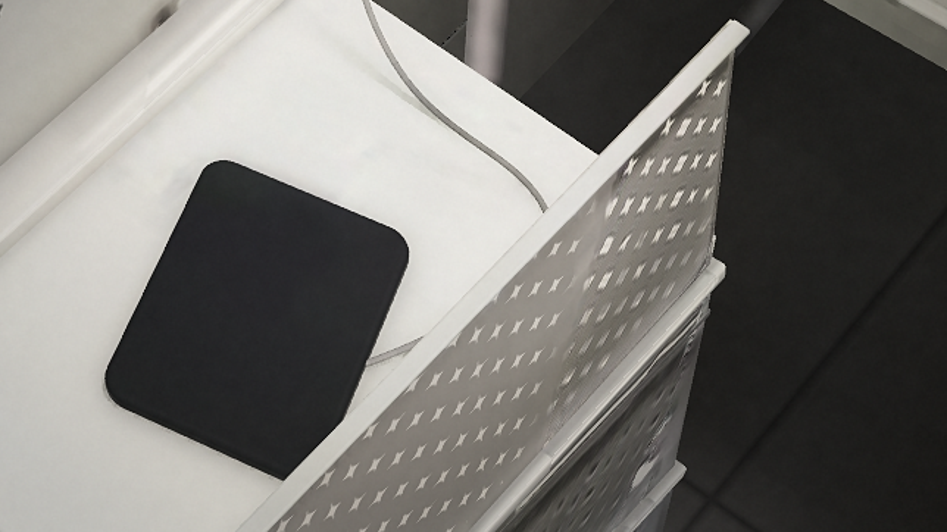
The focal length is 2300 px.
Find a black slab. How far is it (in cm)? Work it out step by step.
Location: (222, 360)
Endpoints: (152, 270), (366, 367)
Apparent size = √((366 - 152)² + (367 - 270)²) = 235 px
True size ≈ 11.8 cm
Distance = focal length × true size / apparent size = 2300 × 11.8 / 235 = 115.5 cm
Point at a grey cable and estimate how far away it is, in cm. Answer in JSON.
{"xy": [368, 9], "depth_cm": 115.8}
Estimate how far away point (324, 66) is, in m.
1.209
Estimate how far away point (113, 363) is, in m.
1.102
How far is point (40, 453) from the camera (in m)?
1.088
